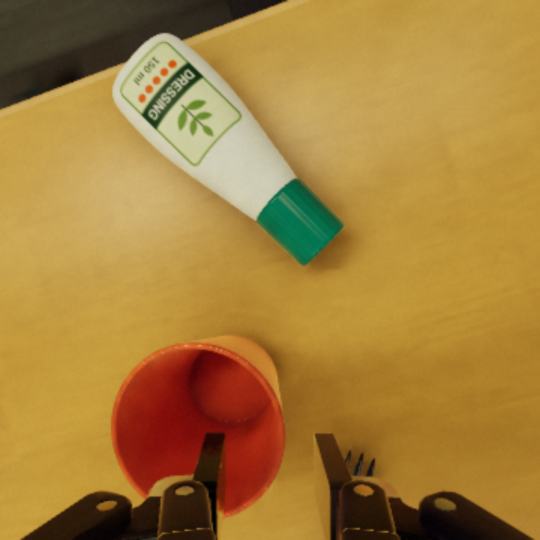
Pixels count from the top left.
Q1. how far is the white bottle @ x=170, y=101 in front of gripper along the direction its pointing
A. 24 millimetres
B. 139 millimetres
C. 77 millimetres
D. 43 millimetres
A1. C

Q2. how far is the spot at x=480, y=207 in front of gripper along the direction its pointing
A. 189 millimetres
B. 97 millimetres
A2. B

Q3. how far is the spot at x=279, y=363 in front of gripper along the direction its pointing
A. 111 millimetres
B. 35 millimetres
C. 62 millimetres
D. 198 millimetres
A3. A

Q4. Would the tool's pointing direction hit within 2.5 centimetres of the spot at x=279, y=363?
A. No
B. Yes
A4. B

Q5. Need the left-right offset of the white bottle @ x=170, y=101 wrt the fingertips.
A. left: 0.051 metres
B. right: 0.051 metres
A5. A

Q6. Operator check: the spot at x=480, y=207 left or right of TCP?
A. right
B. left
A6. A

